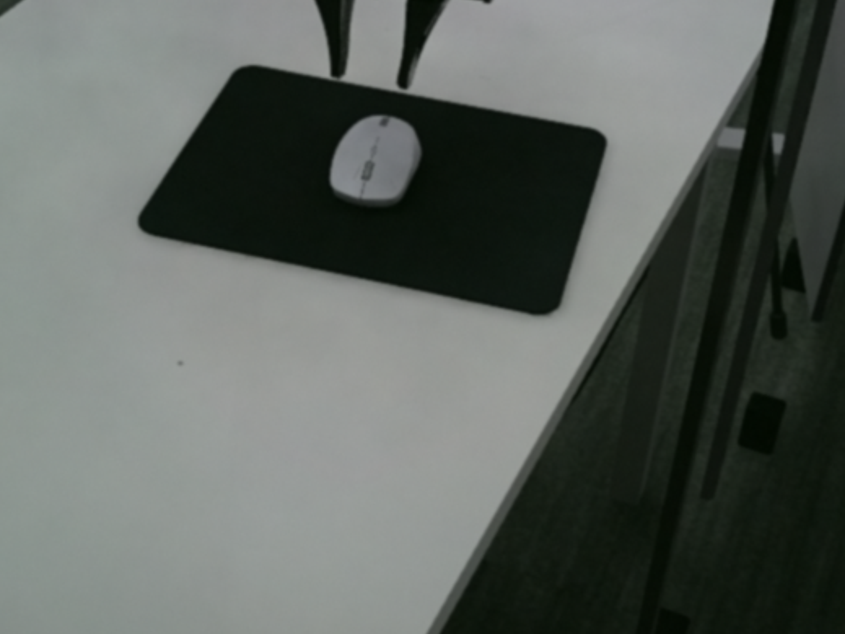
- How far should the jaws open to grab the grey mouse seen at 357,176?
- Maybe 6.0 centimetres.
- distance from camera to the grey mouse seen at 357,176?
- Estimated at 119.0 centimetres.
